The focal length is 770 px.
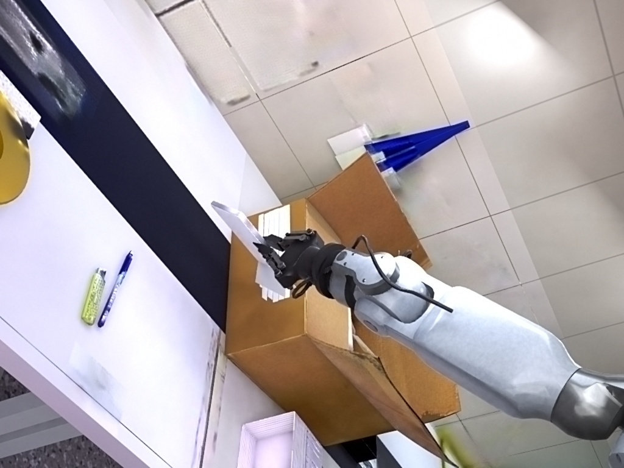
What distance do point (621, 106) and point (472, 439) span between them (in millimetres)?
1238

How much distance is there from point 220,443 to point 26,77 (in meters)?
0.60

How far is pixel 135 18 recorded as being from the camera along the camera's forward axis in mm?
1377

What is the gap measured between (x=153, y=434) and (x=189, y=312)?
0.24m

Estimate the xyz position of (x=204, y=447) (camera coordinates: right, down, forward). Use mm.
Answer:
(-159, 315, 1130)

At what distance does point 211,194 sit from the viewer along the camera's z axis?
143.5cm

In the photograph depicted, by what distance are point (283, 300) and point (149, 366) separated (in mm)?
299

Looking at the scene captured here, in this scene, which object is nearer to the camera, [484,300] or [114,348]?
[484,300]

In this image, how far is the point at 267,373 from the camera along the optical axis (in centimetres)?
132.2

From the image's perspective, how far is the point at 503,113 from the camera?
5.210 feet

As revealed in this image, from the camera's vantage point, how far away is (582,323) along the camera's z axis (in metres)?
2.02

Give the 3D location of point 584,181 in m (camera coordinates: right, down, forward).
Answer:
(0.605, -0.117, 1.703)

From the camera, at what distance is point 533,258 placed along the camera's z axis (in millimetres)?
1867

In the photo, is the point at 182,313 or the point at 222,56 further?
the point at 222,56

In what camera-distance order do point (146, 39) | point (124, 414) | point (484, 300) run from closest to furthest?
point (484, 300), point (124, 414), point (146, 39)

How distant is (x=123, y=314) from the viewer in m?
1.05

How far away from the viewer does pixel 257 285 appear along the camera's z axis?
53.01 inches
